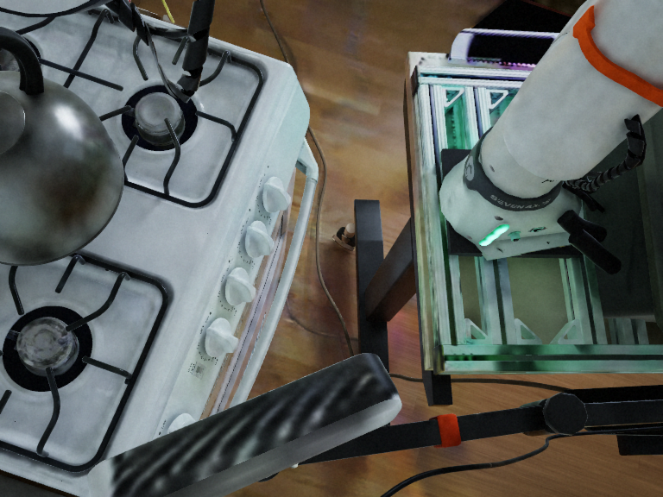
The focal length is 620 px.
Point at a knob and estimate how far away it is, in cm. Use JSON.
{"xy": [236, 282], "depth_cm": 79.8}
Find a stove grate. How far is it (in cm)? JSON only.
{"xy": [211, 52], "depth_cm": 86.6}
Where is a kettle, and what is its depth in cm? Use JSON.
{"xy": [50, 202], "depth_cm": 58.7}
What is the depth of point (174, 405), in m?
0.751
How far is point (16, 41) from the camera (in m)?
0.535
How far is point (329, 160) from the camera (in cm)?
186.6
